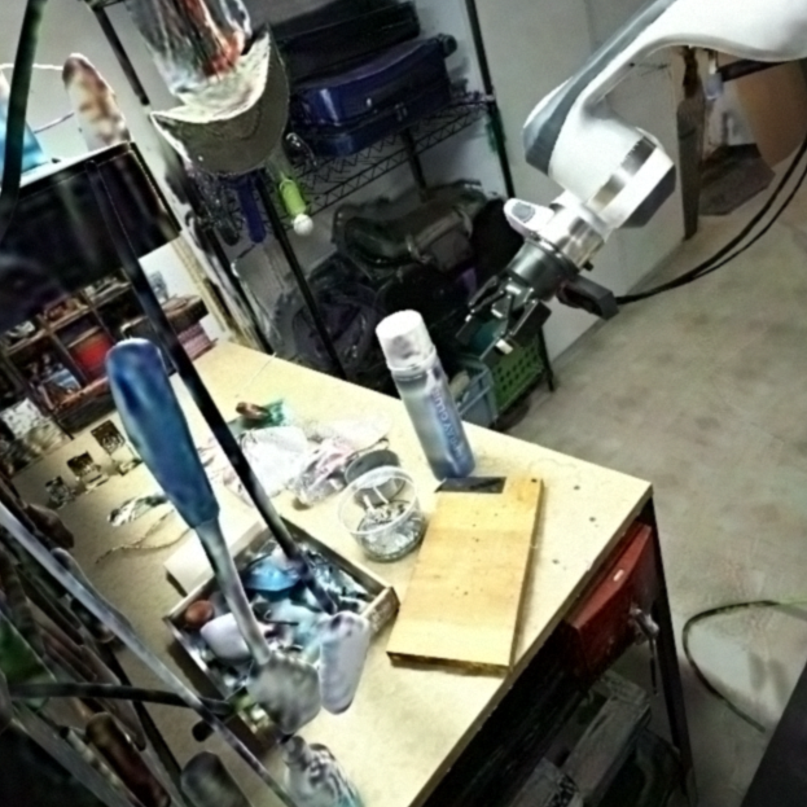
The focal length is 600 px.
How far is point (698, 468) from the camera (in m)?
1.91
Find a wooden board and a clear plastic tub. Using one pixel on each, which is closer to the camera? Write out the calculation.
Wooden board: at (474, 605), depth ≈ 66.8 cm
Clear plastic tub: at (391, 538), depth ≈ 76.7 cm
Compare the depths: 66.8 < 76.7
Closer to the camera: wooden board
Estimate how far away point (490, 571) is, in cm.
69.7
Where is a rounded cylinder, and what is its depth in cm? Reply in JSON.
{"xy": [140, 785], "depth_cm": 42.7}
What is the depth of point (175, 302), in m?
1.56
